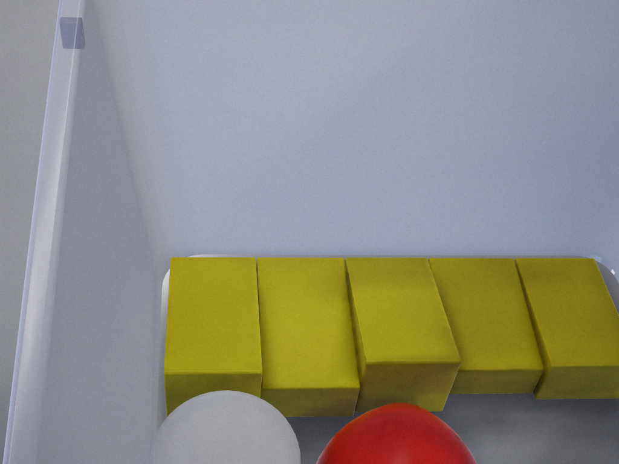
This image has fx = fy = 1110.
(1) Depth of the spot at pixel 515,385 from the viewer in centimeters? Use a full sentence.
Solution: In this image, the depth of the spot at pixel 515,385 is roughly 33.5 centimeters.
(2) Give the depth of the spot at pixel 286,355 relative to the camera. (Unit: centimeters) Use a full sentence.
Solution: The distance between the lens and the spot at pixel 286,355 is 32.3 centimeters.
(3) Estimate how far the spot at pixel 286,355 lies from the spot at pixel 255,425 in the physical scene. (Unit: centimeters) Use a full sentence.
Solution: A straight line from the spot at pixel 255,425 to the spot at pixel 286,355 would be 5.3 centimeters long.
(4) What's the depth of the spot at pixel 255,425 in this frame in centimeters? Use a full sentence.
Solution: The spot at pixel 255,425 lies at roughly 27.2 centimeters from the camera.
(5) Where along the depth axis is the spot at pixel 290,267, counting from the camera in centimeters? Use a full sentence.
Solution: Along the camera's viewing axis, the spot at pixel 290,267 is 35.1 centimeters out.
(6) What's the spatial distance between the spot at pixel 356,307 and the spot at pixel 27,19 in centimeters? Use a full sentence.
Solution: The 3D distance between the spot at pixel 356,307 and the spot at pixel 27,19 comes to 18.2 centimeters.
